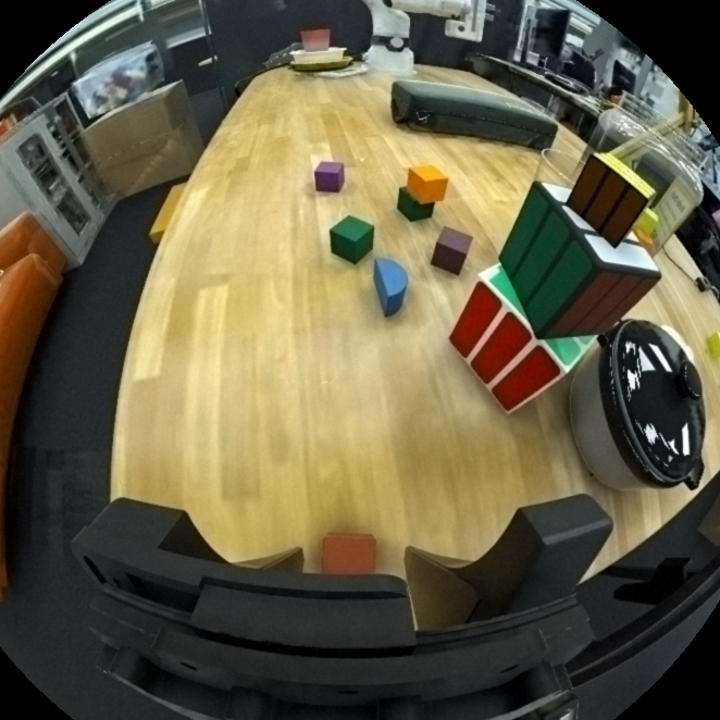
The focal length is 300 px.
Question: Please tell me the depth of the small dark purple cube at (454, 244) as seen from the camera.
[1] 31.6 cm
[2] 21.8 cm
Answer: [2] 21.8 cm

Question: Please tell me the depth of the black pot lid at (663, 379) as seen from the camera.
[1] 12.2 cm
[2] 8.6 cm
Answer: [1] 12.2 cm

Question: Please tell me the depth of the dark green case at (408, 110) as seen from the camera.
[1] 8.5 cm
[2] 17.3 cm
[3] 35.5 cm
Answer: [3] 35.5 cm

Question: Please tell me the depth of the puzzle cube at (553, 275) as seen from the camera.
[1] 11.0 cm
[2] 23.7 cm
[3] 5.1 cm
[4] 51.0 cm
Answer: [1] 11.0 cm

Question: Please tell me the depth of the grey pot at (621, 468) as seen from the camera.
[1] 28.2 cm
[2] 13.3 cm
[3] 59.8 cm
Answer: [2] 13.3 cm

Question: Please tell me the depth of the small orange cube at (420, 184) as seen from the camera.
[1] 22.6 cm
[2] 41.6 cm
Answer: [1] 22.6 cm

